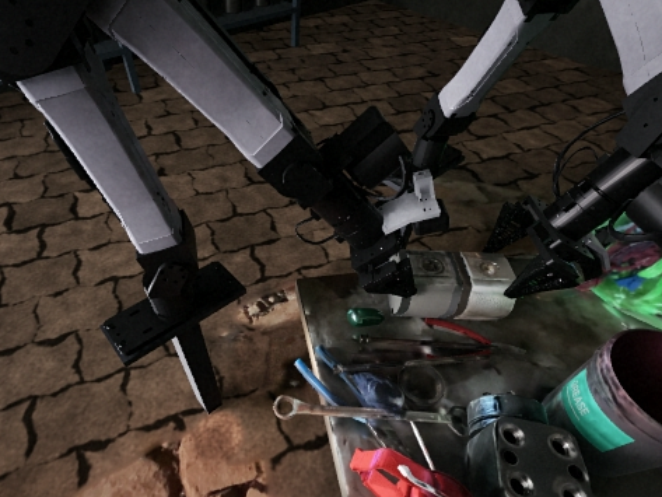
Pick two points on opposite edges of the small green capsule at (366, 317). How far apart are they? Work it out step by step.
Actual size ≈ 5.6 cm
Edge pixels: (347, 317), (384, 317)
Apparent size = 384 − 347 = 37 px
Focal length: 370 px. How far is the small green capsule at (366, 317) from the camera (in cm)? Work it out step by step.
Depth = focal length × actual size ÷ apparent size = 370 × 5.6 ÷ 37 = 56.0 cm
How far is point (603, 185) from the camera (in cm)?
41.8
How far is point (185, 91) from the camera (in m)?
0.309
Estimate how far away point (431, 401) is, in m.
0.486
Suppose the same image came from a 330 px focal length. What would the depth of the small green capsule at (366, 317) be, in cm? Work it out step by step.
Depth = focal length × actual size ÷ apparent size = 330 × 5.6 ÷ 37 = 49.9 cm
